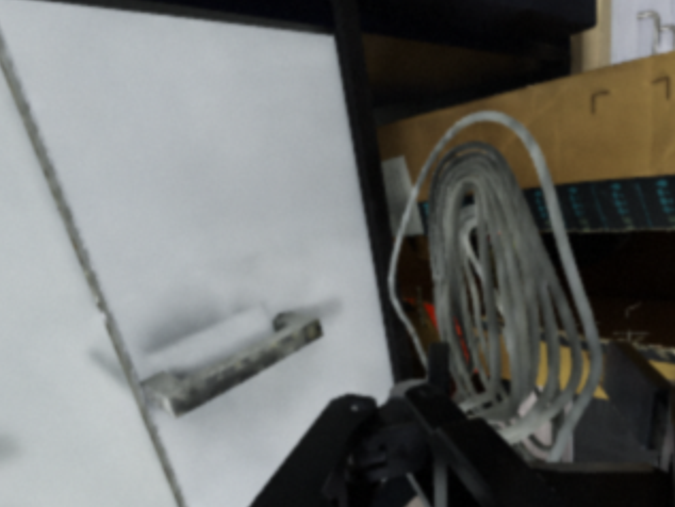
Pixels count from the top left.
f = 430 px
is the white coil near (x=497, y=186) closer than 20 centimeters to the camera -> yes
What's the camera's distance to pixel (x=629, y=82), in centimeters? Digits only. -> 26.3
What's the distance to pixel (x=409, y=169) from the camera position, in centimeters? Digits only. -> 44.3
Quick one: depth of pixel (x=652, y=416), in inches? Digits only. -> 4.1
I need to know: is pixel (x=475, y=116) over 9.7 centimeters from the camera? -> yes
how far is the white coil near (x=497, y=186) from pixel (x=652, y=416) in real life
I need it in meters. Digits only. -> 0.086
